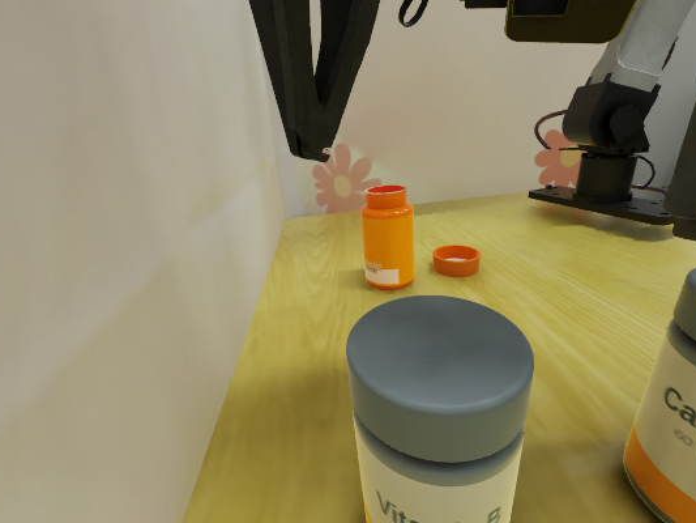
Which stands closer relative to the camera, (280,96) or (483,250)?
(280,96)

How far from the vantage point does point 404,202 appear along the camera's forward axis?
0.292m

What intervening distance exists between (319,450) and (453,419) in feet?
0.414

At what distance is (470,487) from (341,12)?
0.422ft

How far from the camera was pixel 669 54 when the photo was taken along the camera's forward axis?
14.14 inches

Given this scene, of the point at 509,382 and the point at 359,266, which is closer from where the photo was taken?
the point at 509,382

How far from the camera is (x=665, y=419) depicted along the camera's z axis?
11.2 centimetres

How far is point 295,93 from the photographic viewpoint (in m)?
0.074

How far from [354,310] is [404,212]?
0.100 m

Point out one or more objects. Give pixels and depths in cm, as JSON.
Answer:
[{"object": "orange vitamin bottle", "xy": [384, 232], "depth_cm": 28.9}, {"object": "orange bottle lid", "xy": [449, 263], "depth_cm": 32.4}, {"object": "vitamin jar lid", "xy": [477, 357], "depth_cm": 7.9}]

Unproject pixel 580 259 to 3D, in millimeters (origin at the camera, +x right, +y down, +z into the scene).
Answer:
(256, -2, 338)

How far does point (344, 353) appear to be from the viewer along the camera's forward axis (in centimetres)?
23.7

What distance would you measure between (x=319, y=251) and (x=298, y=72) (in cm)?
37.0

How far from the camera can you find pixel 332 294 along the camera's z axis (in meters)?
0.322

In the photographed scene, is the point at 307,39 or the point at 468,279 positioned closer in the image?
the point at 307,39

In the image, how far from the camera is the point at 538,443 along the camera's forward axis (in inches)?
6.14

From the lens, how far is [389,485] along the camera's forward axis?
83 millimetres

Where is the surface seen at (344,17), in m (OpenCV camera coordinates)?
(-0.001, -0.068, 0.089)
